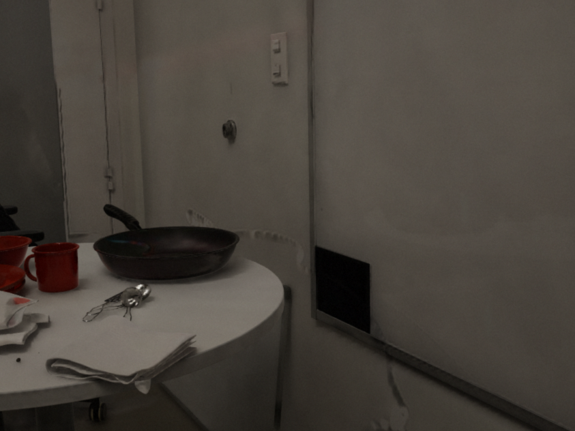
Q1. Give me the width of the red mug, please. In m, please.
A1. 0.11

